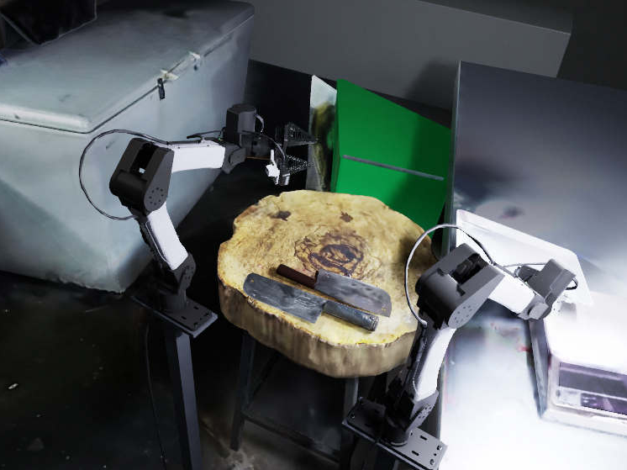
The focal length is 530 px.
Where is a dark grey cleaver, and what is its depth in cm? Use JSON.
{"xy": [312, 309], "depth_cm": 135.0}
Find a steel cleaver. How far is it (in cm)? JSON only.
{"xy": [374, 303], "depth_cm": 141.2}
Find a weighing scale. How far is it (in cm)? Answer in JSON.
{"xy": [614, 343], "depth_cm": 127.6}
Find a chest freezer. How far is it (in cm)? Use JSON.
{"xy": [65, 68], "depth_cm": 212.5}
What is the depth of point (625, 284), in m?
1.632
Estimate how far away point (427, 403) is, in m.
1.018
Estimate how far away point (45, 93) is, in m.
1.960
